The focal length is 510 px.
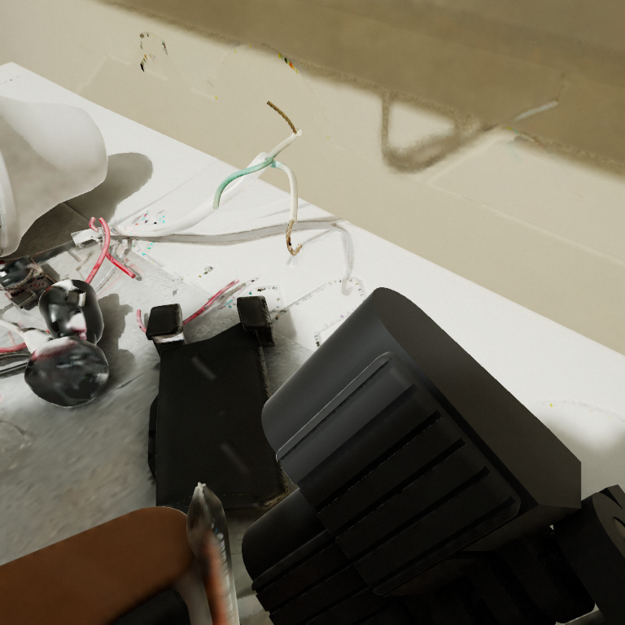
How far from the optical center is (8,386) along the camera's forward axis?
311 mm

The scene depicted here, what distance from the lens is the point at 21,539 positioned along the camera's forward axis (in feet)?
0.823

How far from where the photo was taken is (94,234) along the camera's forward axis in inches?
15.38

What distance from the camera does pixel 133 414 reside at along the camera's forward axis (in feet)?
0.966

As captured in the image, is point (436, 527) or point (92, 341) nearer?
point (436, 527)

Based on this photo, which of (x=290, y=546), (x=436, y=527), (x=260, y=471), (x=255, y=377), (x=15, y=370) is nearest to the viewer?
(x=436, y=527)

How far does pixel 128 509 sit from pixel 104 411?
0.064 meters

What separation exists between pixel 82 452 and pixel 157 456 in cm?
5.4

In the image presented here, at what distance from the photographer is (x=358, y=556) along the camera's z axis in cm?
5.9

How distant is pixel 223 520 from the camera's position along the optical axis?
72 mm

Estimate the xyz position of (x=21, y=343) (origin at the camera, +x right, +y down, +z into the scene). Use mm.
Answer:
(-186, 20, 324)

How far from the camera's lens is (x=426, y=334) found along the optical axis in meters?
0.060

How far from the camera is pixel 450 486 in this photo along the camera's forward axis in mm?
50

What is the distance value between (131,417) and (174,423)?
40 mm

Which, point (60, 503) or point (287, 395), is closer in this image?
point (287, 395)

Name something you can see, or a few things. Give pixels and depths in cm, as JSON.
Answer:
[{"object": "black rounded gadget", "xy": [76, 365], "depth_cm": 28.4}, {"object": "small black electrical component", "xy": [23, 270], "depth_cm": 35.6}]

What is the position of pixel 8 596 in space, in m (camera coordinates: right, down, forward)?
(-0.040, 0.037, 0.066)

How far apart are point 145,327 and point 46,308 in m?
0.059
